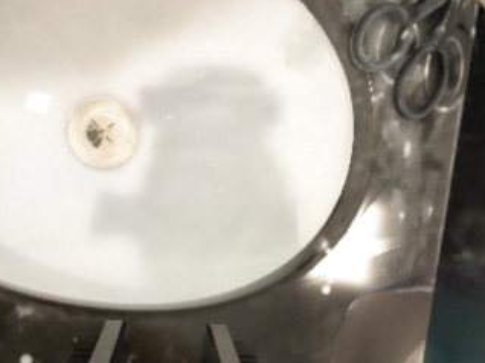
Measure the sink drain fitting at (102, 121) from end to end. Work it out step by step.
Real size: about 5.7 cm
Edges: (102, 96), (102, 167)
Apparent size = 167 - 96 = 71 px
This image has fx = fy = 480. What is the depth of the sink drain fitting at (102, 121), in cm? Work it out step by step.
Distance from the camera = focal length * real size / apparent size = 480 * 5.7 / 71 = 38.5 cm
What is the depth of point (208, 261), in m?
0.355
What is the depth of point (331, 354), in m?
0.325
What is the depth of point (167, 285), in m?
0.331
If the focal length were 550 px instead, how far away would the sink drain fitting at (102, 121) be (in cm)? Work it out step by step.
Distance from the camera = focal length * real size / apparent size = 550 * 5.7 / 71 = 44.2 cm
